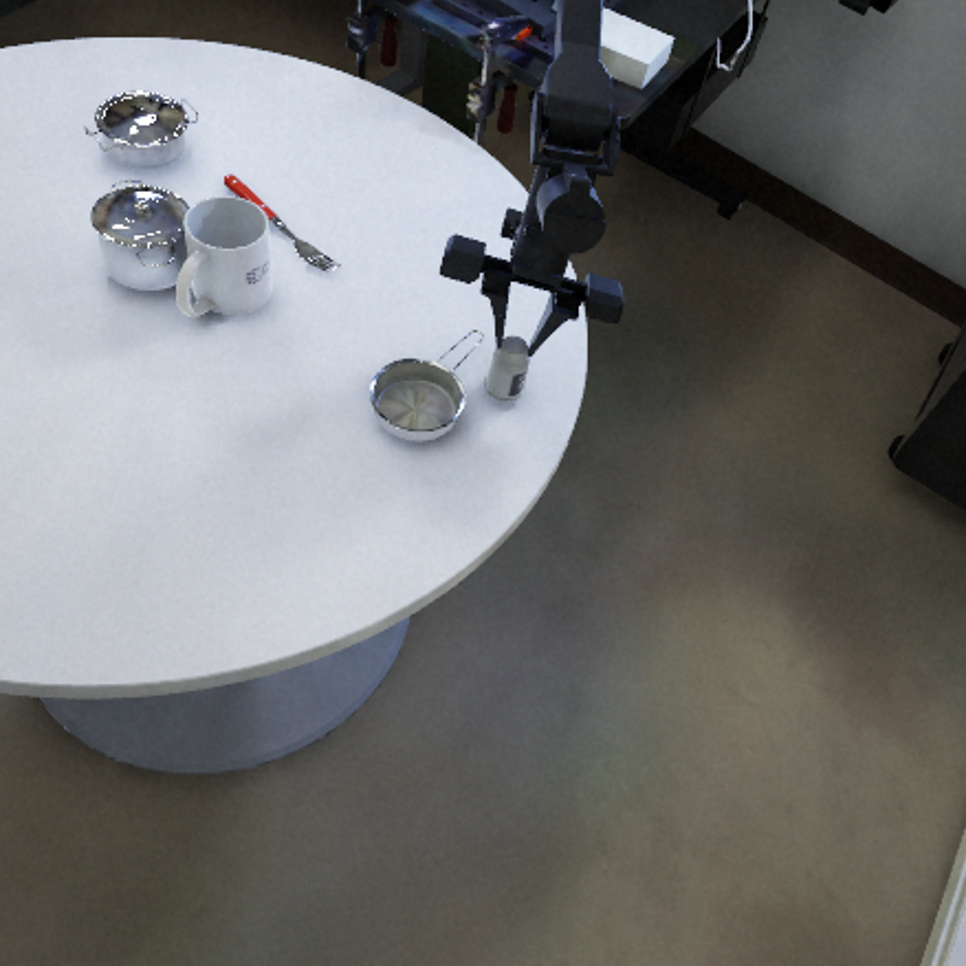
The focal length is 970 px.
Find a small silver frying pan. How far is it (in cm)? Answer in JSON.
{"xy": [438, 392], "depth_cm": 105.9}
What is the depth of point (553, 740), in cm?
161.5
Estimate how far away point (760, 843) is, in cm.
160.0
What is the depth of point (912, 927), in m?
1.582
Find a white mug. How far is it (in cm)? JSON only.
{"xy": [238, 271], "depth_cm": 100.3}
